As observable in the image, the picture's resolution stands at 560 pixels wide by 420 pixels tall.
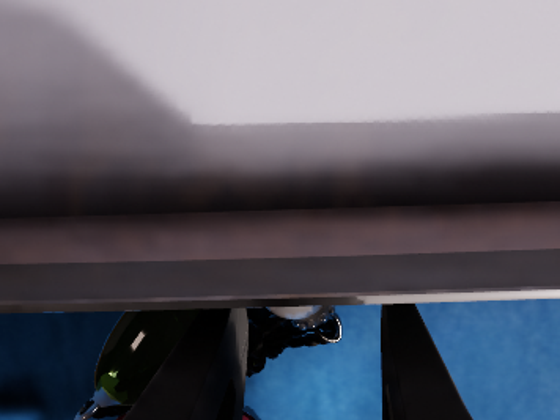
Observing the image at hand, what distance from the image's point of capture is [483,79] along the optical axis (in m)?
0.107

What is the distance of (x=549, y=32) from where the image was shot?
103 millimetres

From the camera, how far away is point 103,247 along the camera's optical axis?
110 millimetres

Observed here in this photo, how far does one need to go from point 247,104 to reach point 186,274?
0.032 m

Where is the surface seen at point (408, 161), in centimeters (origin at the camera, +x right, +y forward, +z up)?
(2.2, 11.3, 0.8)

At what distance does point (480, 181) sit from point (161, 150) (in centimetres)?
5.6

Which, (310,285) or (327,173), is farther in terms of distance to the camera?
(327,173)

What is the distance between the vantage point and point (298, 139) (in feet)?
0.372

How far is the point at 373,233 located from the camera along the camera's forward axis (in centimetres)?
10.7

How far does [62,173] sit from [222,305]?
0.153ft

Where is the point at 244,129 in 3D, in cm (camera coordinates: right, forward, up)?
(-0.6, 11.4, 1.4)

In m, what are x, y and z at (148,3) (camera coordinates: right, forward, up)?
(-0.021, 0.109, 0.034)

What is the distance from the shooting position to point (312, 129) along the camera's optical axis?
4.44 inches

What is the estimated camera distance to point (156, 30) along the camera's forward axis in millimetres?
110

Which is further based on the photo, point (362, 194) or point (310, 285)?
point (362, 194)

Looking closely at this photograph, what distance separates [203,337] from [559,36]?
0.073 metres

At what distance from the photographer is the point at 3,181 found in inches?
4.79

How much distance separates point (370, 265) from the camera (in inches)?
3.81

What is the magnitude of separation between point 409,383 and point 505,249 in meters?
0.029
